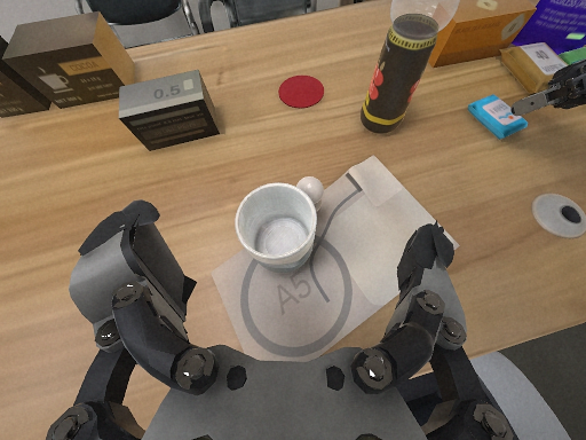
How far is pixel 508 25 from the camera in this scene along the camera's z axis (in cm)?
41.9

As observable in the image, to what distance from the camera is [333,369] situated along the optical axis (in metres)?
0.061

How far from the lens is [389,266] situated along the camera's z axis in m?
0.314

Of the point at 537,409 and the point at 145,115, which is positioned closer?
the point at 145,115

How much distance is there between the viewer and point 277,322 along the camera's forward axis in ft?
0.961

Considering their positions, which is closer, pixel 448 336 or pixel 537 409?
pixel 448 336

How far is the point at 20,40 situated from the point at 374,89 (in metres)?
0.613

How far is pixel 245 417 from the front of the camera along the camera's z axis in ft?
0.177

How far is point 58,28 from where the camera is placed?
404mm

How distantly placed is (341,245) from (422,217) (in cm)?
13.2

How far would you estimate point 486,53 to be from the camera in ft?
1.514

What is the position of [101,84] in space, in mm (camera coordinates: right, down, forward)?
(-374, -264, 440)

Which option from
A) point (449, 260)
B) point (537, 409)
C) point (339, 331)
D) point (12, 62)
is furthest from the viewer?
point (537, 409)

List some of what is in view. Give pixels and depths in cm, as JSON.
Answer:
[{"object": "light grey disc", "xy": [564, 215], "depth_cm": 33.3}, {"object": "bright blue wipes packet", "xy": [503, 120], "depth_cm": 38.2}, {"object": "red round coaster", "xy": [305, 95], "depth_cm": 44.8}, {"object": "black box", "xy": [167, 111], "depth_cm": 35.6}, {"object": "brown printed box", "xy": [82, 55], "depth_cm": 39.4}, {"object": "bottle", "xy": [393, 62], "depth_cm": 30.0}]

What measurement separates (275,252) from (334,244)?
87 millimetres

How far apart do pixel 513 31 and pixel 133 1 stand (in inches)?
58.43

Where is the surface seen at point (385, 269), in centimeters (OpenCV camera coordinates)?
(12.7, 6.9, 31.3)

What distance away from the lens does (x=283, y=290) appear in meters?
0.308
